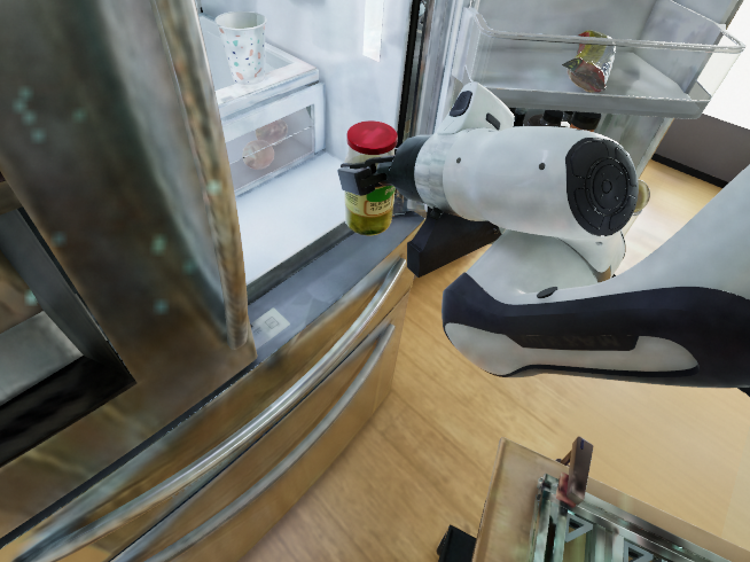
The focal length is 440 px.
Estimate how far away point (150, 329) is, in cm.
48.5
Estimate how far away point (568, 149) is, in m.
0.30
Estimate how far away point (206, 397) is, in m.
0.65
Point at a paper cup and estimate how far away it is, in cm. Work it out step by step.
Location: (240, 55)
Endpoints: (240, 11), (240, 84)
Size in the image = 84 - 11 = 73 px
Physical size ≈ 13.3 cm
Distance from the camera = focal length · physical size / size in the image = 440 · 13.3 / 73 = 80.2 cm
